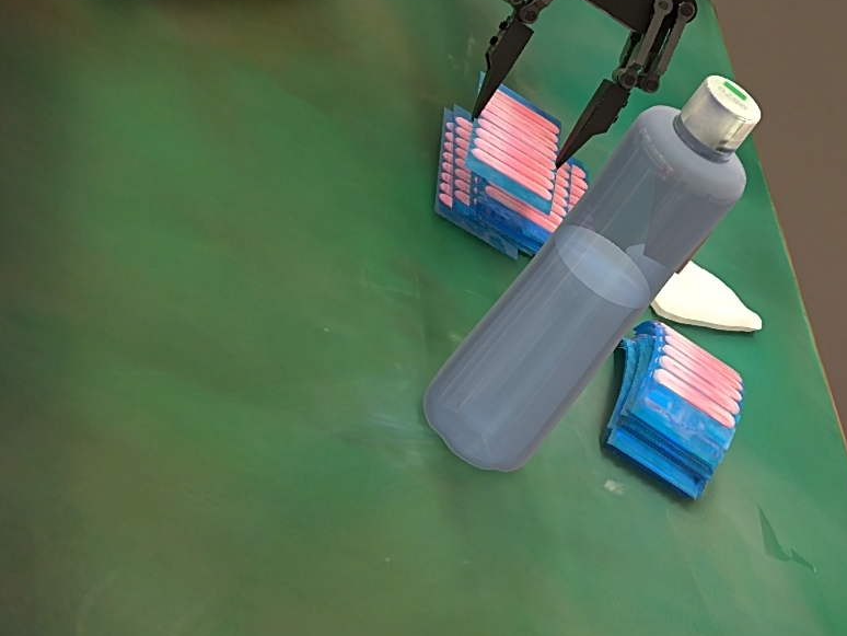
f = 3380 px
Question: The translucent bottle at x=573, y=316 less wide than 0.07 m?
Answer: Yes.

